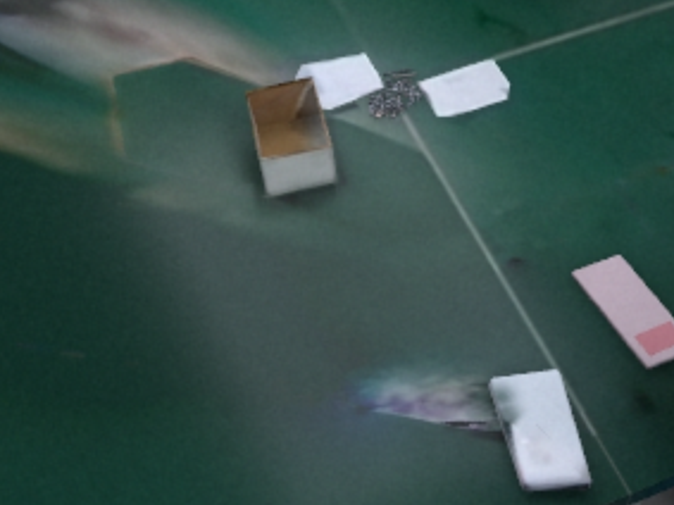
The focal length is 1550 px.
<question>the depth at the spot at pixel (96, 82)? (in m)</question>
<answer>1.98</answer>
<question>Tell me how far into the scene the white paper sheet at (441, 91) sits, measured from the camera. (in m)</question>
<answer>1.97</answer>
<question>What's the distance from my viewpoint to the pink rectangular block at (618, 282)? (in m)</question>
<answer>1.80</answer>
